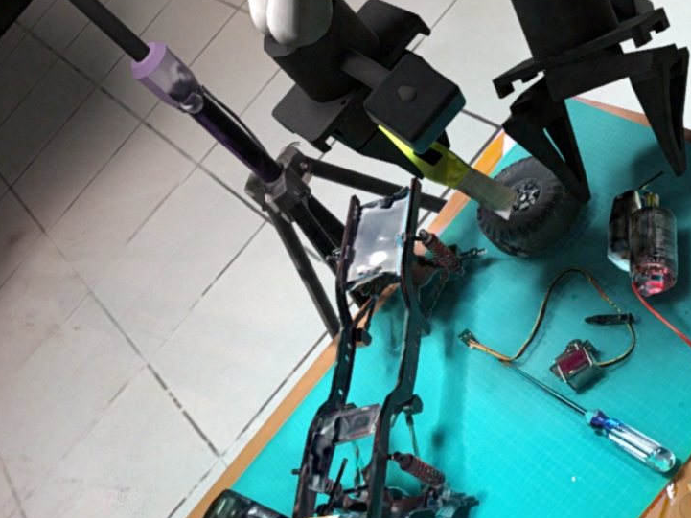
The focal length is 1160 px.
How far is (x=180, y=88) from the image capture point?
94.5cm

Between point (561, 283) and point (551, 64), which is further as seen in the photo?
point (561, 283)

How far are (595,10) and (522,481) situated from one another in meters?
0.297

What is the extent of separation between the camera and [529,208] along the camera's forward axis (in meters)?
0.830

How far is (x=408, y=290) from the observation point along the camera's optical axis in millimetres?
816

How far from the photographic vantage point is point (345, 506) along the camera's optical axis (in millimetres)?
783

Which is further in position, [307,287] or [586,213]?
[307,287]

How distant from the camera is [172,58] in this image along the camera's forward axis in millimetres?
938

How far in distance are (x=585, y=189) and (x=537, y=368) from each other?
125 mm

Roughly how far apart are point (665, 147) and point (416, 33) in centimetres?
17.2

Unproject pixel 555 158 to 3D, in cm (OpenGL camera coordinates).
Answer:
(13.7, 6.6, -76.5)

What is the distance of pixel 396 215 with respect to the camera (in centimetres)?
86.3

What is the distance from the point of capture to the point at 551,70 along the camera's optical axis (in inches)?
28.79

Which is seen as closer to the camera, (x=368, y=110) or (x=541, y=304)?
(x=368, y=110)

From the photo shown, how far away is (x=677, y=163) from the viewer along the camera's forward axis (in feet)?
2.422

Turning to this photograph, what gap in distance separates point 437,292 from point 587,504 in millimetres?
214

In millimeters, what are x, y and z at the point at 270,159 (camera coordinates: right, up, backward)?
(-66, 88, -1023)
